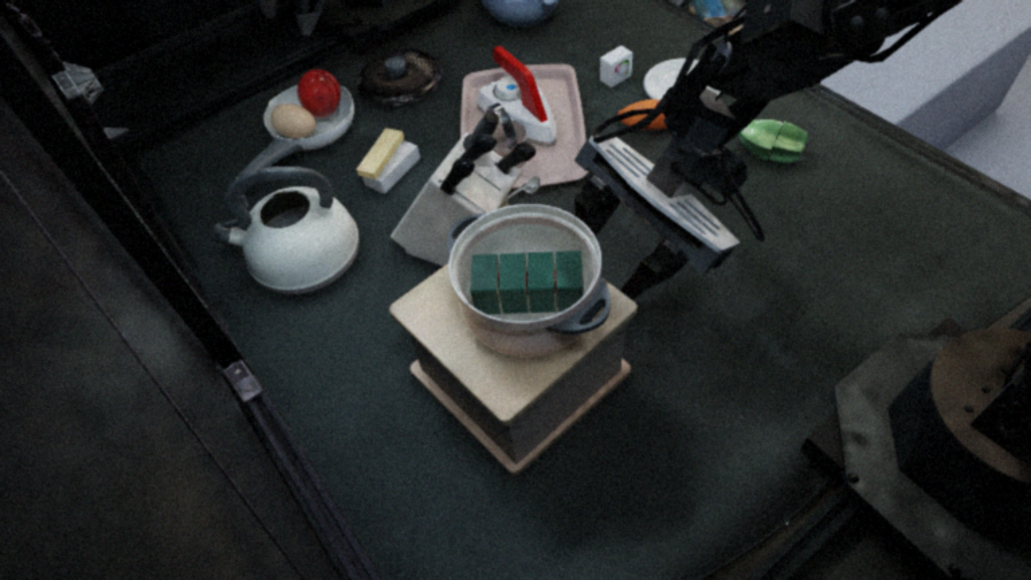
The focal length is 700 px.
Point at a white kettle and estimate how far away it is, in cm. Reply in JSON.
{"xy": [301, 245], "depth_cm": 71.0}
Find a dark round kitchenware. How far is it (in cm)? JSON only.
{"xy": [381, 79], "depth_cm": 93.5}
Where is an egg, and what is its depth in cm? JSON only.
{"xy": [289, 113], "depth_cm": 85.8}
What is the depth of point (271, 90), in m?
0.96
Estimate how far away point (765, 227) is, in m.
0.75
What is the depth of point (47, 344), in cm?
21.6
